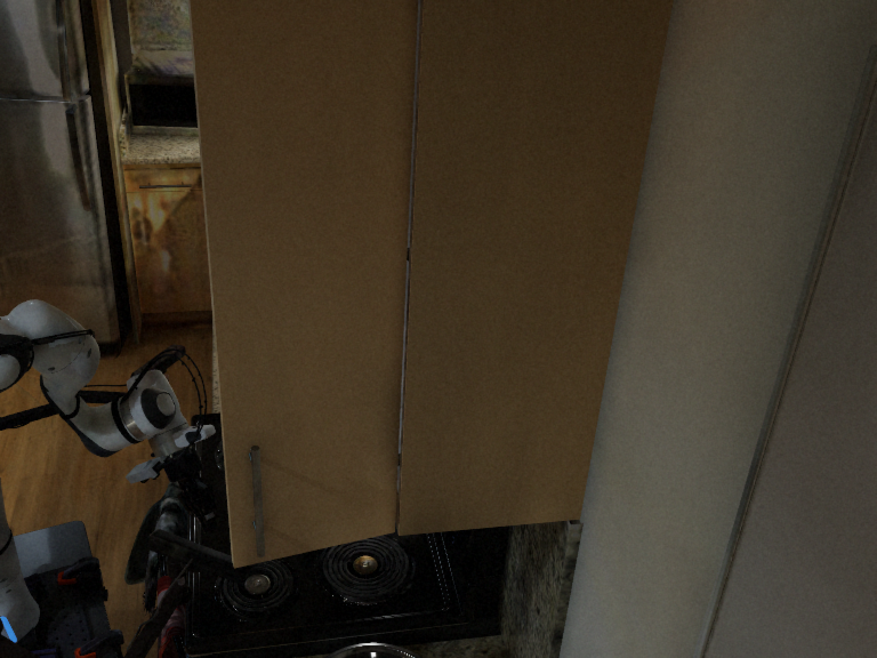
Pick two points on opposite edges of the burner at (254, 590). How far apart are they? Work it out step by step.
Actual size ≈ 14.4 cm
Edges: (231, 605), (289, 571)
Size in pixels = √((289 − 231)² + (605 − 571)²) = 67 px
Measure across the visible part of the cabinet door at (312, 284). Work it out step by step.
Actual size ≈ 25.7 cm
Edges: (210, 284), (405, 284)
Size in pixels = 405 − 210 = 195 px
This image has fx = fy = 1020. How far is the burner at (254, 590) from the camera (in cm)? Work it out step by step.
Distance = focal length × actual size ÷ size in pixels = 1020 × 14.4 ÷ 67 = 219.2 cm
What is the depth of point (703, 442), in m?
1.18
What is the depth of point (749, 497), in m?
1.07
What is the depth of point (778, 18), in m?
0.96
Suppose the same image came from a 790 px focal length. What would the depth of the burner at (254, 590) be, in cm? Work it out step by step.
Distance = focal length × actual size ÷ size in pixels = 790 × 14.4 ÷ 67 = 169.8 cm
